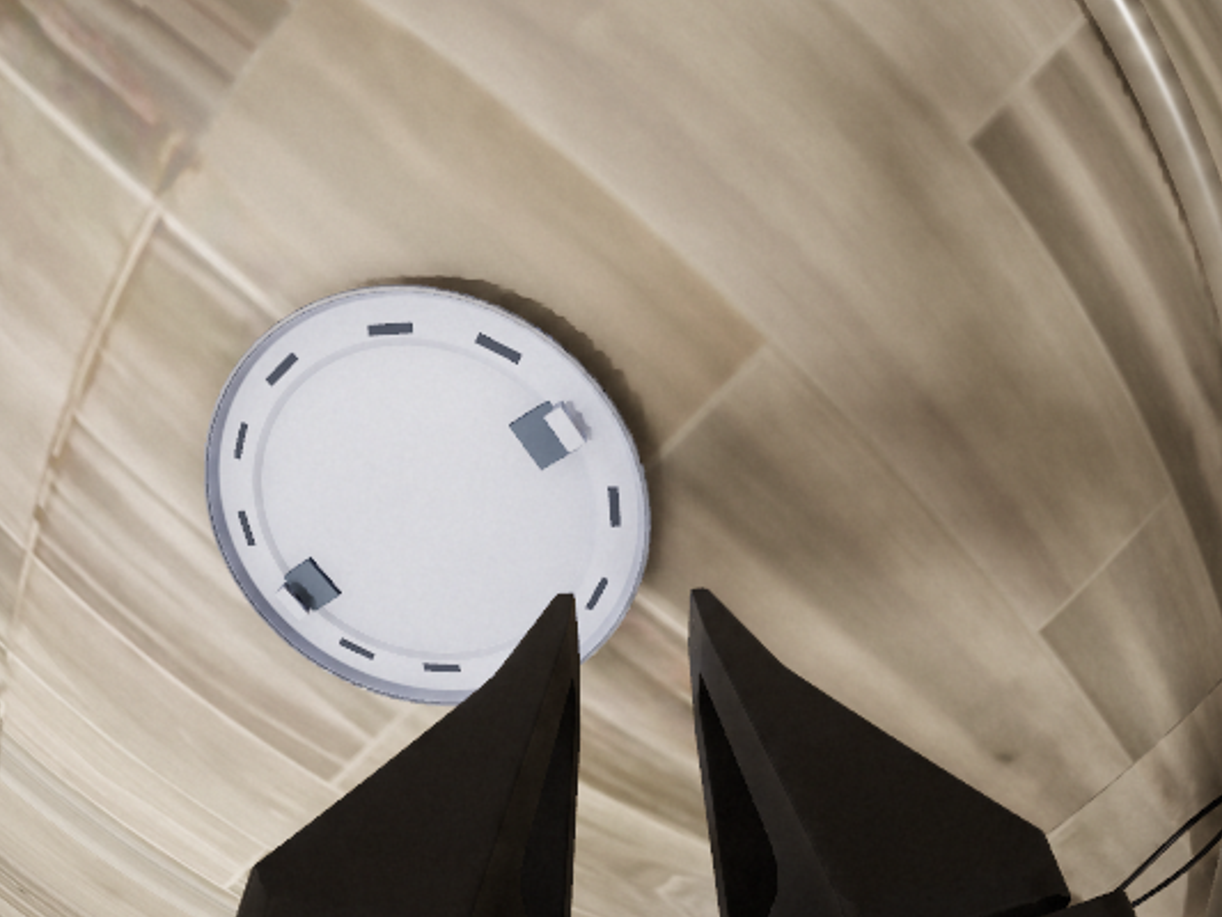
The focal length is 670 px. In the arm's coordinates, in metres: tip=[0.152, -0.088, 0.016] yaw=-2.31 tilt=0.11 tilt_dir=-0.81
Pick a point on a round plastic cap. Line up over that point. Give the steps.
Round plastic cap: at (400, 413)
Where the gripper would land: (625, 507)
Gap right in the picture: about -0.050 m
Gap up in the picture: about 0.025 m
Picture right, in the arm's axes = (cos(yaw), sin(yaw)) = (cos(-2.31), sin(-2.31)) = (-0.674, -0.739)
Picture up, in the arm's axes = (-sin(yaw), cos(yaw)) = (0.739, -0.674)
Move = gap right * picture right + gap up * picture up = -0.050 * (-0.674, -0.739) + 0.025 * (0.739, -0.674) = (0.052, 0.020) m
New position = tip + move = (0.152, -0.088) + (0.052, 0.020) = (0.204, -0.068) m
Distance to move = sqrt(0.052^2 + 0.020^2) = 0.056 m
Lined up before moving (within 0.02 m)? 0.056 >= 0.02, so no
